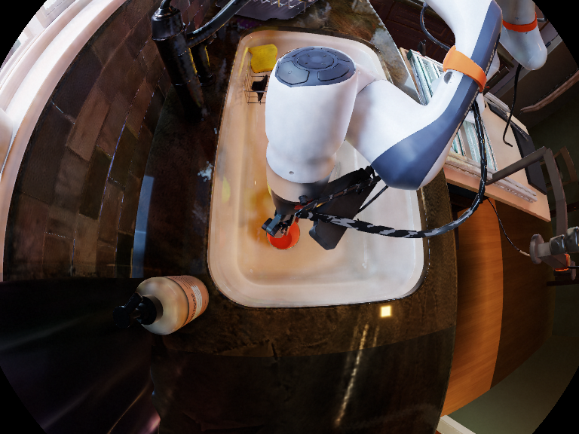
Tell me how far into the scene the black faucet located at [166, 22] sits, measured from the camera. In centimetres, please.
17.6

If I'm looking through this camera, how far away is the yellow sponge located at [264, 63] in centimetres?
50.8

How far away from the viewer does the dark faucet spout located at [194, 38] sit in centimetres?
23.3

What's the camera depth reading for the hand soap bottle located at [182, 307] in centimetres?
20.7

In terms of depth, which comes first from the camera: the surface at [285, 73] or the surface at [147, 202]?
surface at [285, 73]

